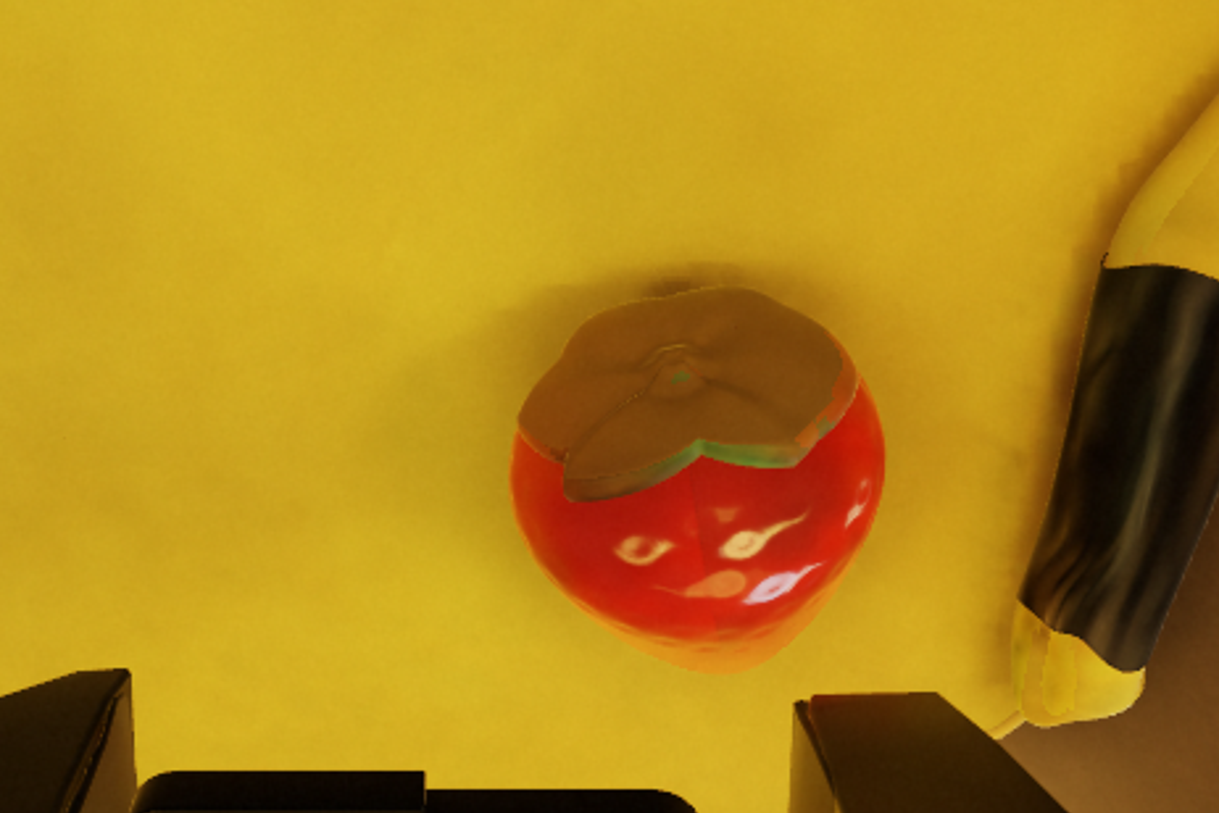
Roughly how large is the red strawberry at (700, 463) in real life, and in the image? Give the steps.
Physical size: about 4.0 cm
Opposite edges: (595, 622), (801, 313)
Size in the image = sqrt((801 - 595)^2 + (622 - 313)^2) = 371 px
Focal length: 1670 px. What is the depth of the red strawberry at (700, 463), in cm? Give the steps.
Depth = focal length * physical size / size in the image = 1670 * 4.0 / 371 = 18.0 cm
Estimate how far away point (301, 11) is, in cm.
18.6
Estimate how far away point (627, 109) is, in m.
0.189
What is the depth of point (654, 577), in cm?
17.1
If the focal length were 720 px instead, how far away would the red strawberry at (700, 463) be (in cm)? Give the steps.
Depth = focal length * physical size / size in the image = 720 * 4.0 / 371 = 7.8 cm
